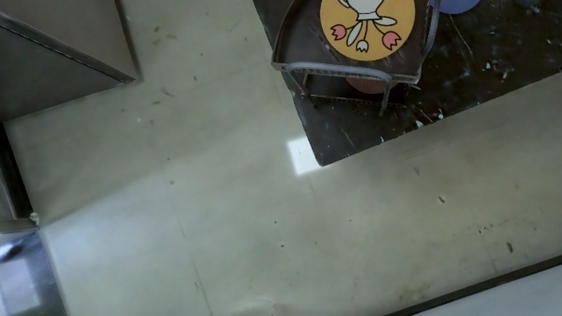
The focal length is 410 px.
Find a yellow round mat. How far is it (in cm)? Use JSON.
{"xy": [367, 18], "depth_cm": 68.4}
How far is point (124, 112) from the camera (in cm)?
175.4
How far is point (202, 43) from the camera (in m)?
1.737
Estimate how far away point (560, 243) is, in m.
1.672
